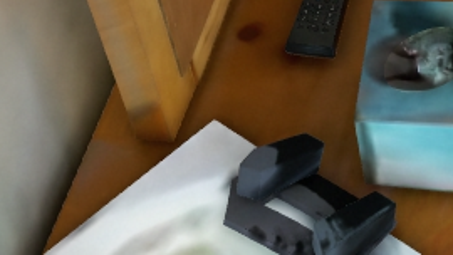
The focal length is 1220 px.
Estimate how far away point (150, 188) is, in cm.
114.3
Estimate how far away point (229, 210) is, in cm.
110.8
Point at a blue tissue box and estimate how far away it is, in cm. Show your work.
Position in the image: (423, 93)
Opposite edges: (419, 189), (432, 1)
Apparent size = sqrt((432 - 419)**2 + (189 - 1)**2) = 188 px
True size ~ 17.3 cm
Distance from the camera = focal length * true size / apparent size = 1220 * 17.3 / 188 = 112.3 cm
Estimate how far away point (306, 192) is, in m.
1.11
